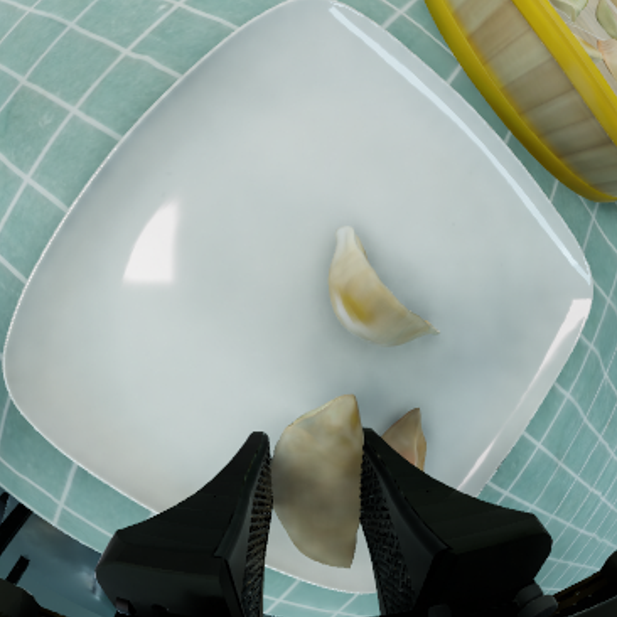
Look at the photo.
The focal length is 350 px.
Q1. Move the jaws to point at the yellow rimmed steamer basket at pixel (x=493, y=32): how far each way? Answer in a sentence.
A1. The gripper is lined up with the yellow rimmed steamer basket at pixel (x=493, y=32) once it moves 9.7 centimeters right and 18.5 centimeters up.

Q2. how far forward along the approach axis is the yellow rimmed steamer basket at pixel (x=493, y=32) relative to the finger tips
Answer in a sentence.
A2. The forward distance from the fingertips along the gripper's axis to the yellow rimmed steamer basket at pixel (x=493, y=32) is 4.7 centimeters.

